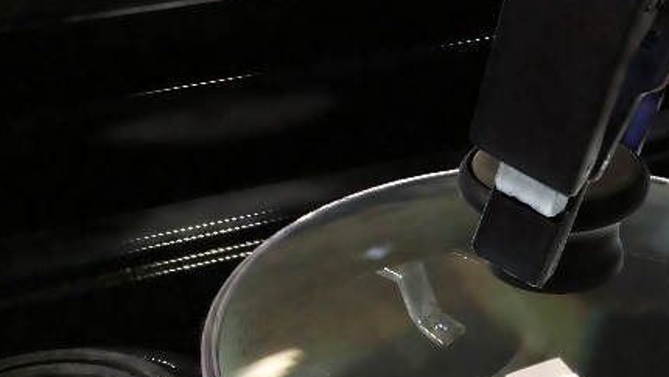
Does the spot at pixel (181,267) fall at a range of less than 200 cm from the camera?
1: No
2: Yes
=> 2
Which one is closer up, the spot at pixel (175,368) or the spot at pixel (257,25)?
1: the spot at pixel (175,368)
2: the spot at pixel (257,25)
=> 1
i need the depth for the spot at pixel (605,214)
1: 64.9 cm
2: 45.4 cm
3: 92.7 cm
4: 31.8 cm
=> 4
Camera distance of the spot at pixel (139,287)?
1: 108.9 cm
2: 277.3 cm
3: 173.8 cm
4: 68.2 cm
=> 4
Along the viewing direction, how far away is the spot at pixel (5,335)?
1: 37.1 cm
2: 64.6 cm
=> 2
